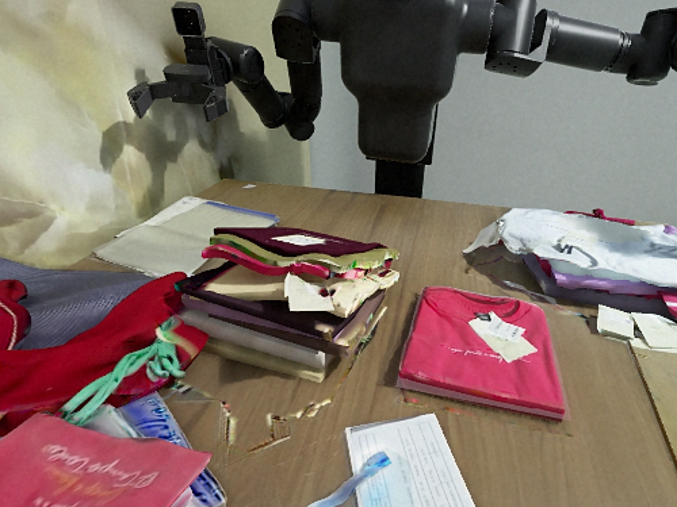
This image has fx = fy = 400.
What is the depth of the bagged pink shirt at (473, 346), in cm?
51.5
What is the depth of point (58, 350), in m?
0.421
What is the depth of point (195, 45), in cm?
76.6
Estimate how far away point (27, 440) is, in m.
0.363
